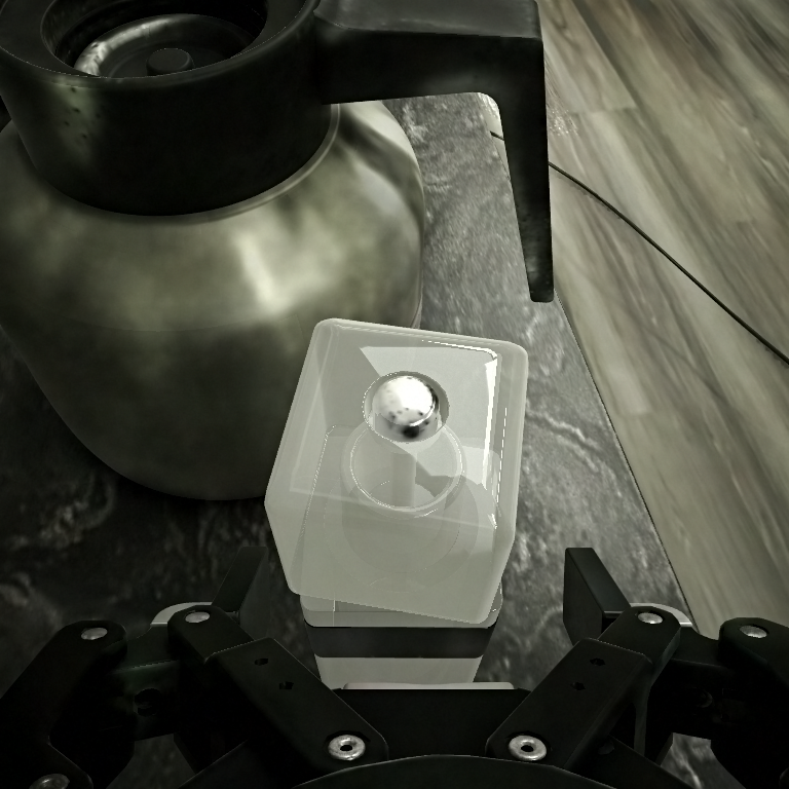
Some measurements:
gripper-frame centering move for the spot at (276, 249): left: 4.1 centimeters, up: 8.8 centimeters
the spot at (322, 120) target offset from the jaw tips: left: 2.8 centimeters, up: 12.7 centimeters, forward: 4.8 centimeters
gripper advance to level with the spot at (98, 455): 9.1 centimeters
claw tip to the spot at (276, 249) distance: 10.3 centimeters
